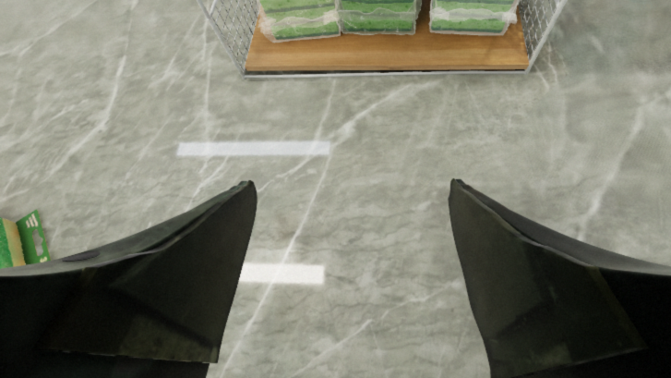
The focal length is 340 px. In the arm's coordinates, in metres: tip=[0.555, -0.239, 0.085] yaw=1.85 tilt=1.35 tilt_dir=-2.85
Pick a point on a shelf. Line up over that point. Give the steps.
Shelf: pixel (512, 46)
Spot straight below the gripper: (371, 248)
Offset right in the image ≈ 0.146 m
Offset up in the image ≈ 0.194 m
Image right, in the arm's axes = (cos(yaw), sin(yaw)) = (cos(1.85), sin(1.85)) = (-0.276, 0.961)
Image up, in the arm's axes = (-sin(yaw), cos(yaw)) = (-0.961, -0.276)
Move = offset right * image right + offset up * image up = 0.146 * (-0.276, 0.961) + 0.194 * (-0.961, -0.276) = (-0.227, 0.087) m
Target = tip + move = (0.555, -0.239) + (-0.227, 0.087) = (0.328, -0.152) m
Length of the move = sqrt((-0.227)^2 + 0.087^2) = 0.243 m
Lined up before the move (within 0.02 m)? 0.243 >= 0.02, so no
